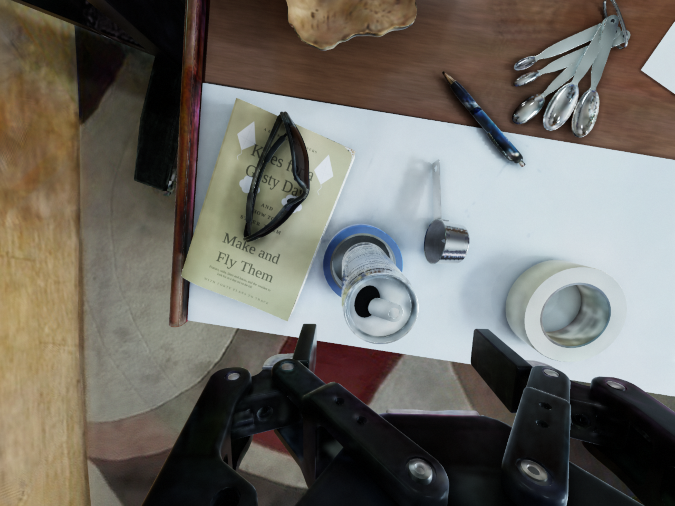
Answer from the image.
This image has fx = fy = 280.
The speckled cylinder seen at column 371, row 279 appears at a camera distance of 19.9 centimetres.
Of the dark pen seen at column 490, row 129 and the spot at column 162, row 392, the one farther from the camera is the spot at column 162, row 392.
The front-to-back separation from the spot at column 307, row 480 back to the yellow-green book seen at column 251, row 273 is 23.3 centimetres.
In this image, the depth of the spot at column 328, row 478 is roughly 6.4 centimetres.
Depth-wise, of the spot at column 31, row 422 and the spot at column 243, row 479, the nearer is the spot at column 243, row 479.
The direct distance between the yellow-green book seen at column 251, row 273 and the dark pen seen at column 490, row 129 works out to 31.8 centimetres.
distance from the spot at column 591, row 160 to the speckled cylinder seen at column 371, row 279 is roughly 32.7 centimetres
